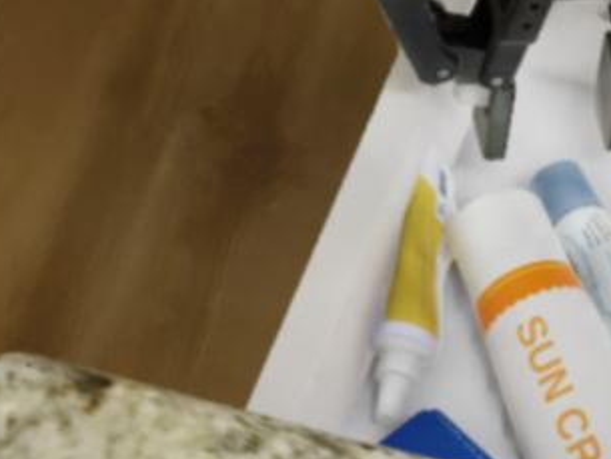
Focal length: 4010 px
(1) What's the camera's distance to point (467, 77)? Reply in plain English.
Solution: About 1.28 meters.
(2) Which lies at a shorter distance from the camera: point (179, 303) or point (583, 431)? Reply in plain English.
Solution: Point (583, 431), by the look of it.
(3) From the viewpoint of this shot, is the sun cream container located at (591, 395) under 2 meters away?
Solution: yes
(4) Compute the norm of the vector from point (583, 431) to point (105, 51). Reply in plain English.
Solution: Around 1.08 meters, point to point.
